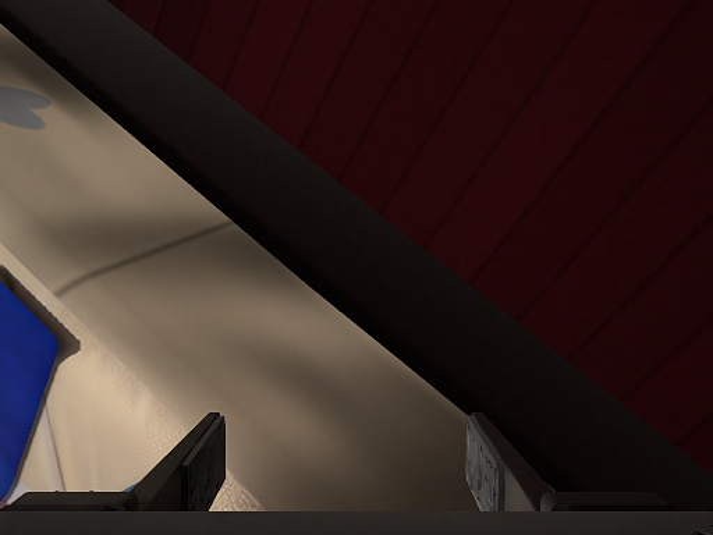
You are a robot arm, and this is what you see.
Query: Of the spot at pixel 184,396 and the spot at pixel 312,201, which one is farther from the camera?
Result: The spot at pixel 312,201.
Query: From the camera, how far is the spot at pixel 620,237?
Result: ~28.3 in.
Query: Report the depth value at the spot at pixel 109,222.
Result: ~20.2 in.
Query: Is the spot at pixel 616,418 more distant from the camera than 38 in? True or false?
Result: False.
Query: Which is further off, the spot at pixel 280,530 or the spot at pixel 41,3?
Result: The spot at pixel 41,3.
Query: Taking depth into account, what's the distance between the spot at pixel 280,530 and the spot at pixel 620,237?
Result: ~28.3 in.
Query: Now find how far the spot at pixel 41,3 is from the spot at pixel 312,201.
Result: ~21.4 in.
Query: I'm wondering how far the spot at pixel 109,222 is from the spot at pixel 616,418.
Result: ~26.3 in.
